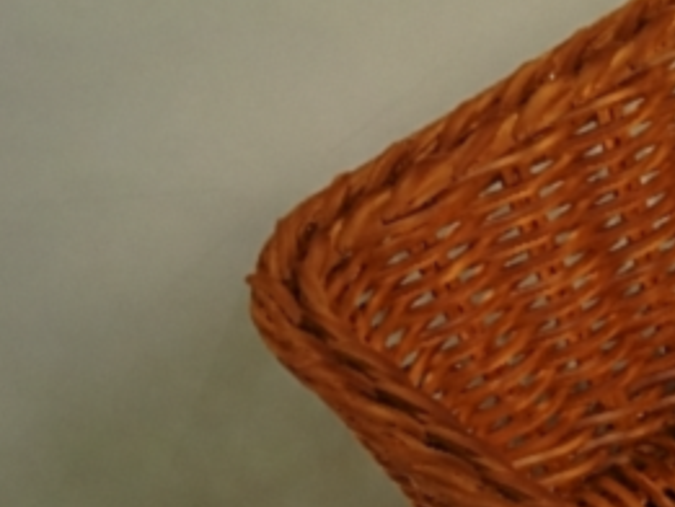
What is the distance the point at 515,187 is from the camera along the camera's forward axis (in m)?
1.33

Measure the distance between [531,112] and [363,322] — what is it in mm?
54

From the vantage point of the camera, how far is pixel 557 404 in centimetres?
135.5

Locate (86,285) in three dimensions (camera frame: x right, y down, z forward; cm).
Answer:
(-5.4, 0.7, 143.9)

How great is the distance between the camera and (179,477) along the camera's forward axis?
1392 millimetres

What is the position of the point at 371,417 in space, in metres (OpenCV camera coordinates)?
(0.006, 0.031, 1.269)

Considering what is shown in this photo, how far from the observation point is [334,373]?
1.28 meters

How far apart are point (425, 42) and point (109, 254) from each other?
0.317 feet

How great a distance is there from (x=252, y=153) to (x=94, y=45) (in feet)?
0.18

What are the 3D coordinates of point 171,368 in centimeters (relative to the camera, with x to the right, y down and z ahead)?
(-3.5, 2.4, 141.8)

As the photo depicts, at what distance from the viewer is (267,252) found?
4.282 feet

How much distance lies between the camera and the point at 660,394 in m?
1.37

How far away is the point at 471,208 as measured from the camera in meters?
1.33

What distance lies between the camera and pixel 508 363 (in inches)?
55.62

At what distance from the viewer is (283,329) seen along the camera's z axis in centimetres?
128.8
